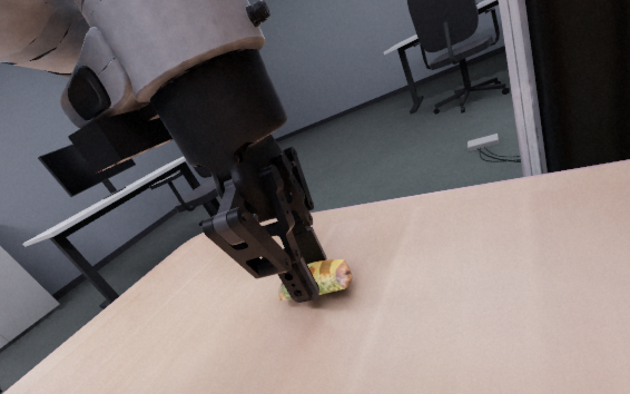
Between the small yellow wrapped candy @ <324, 273> and the point at <107, 140>, the lens is nearest to the point at <107, 140>.
The range from the camera to the point at <320, 246> is 26 centimetres.
Comparing the point at <37, 378> and the point at <282, 355>, the smaller distance from the camera belongs to the point at <282, 355>.
Between the point at <489, 199> and the point at <237, 146>, the one that comes first in depth is the point at <237, 146>.
From the point at <146, 38> to the small yellow wrapped candy @ <324, 273> it is 19 centimetres.
The distance from the camera to the point at <146, 38> is 14 centimetres.
